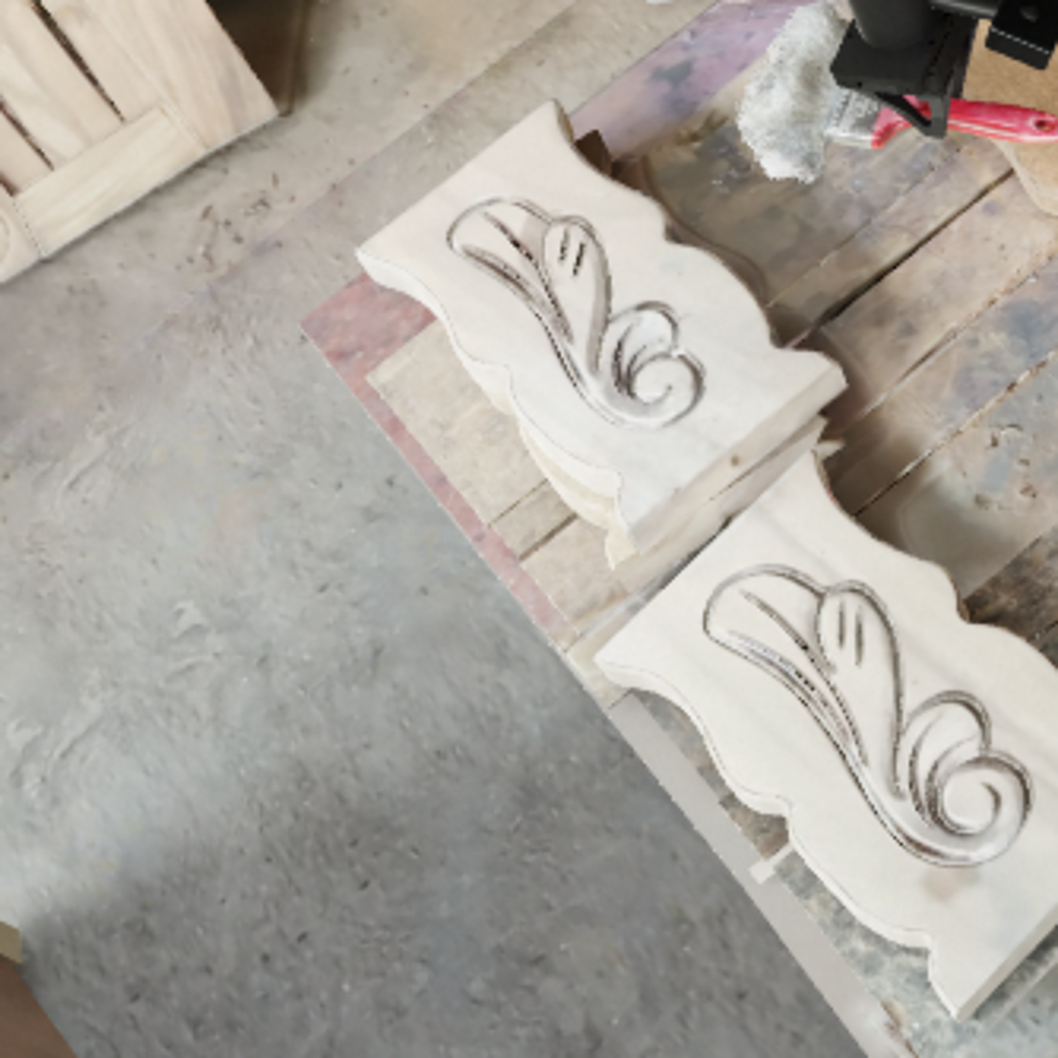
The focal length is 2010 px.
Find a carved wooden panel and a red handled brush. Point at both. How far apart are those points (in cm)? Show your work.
Carved wooden panel: pixel (882, 714), depth ≈ 121.5 cm
Red handled brush: pixel (790, 112), depth ≈ 136.0 cm
Offset in the image plane ≈ 40.8 cm
Depth offset = 136.0 − 121.5 = 14.5 cm
Straight-line distance = √(offset in the image plane² + depth offset²) = √(40.8² + 14.5²) = 43.3 cm
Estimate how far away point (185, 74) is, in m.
2.630
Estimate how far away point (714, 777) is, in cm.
127.0
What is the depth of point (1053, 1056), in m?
1.141
